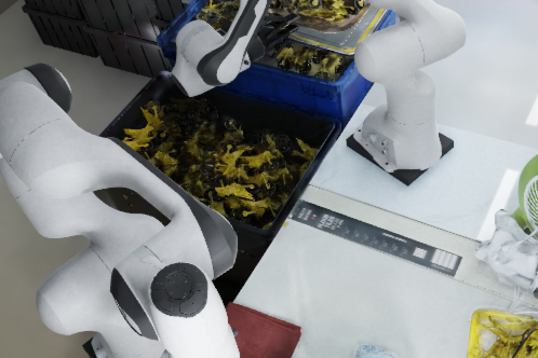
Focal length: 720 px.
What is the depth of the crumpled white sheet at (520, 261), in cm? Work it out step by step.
Physical span ≈ 10.9 cm
Edges: (506, 284), (535, 239)
Span in pixels = sqrt((535 - 506)^2 + (284 - 239)^2) = 54 px
Depth = focal length * physical span / span in pixels = 720 * 10.9 / 54 = 145.3 cm
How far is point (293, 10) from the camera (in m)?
1.847
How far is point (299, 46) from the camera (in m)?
2.061
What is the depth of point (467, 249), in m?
1.572
